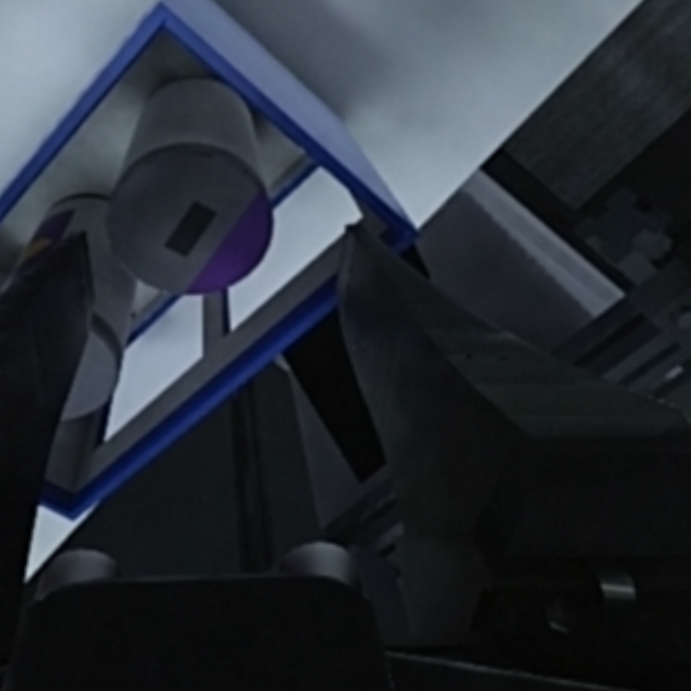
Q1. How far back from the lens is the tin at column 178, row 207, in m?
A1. The tin at column 178, row 207 sits about 0.121 meters away.

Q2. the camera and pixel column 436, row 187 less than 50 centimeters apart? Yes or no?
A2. Yes.

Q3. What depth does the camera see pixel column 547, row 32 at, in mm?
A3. Depth: 188 millimeters.

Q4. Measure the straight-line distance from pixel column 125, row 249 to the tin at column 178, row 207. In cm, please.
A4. Close to 1.9 centimeters.

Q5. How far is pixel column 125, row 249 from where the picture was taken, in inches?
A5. Pixel column 125, row 249 sits about 5.0 inches away.

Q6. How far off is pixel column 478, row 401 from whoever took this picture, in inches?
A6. Somewhere near 2.8 inches.

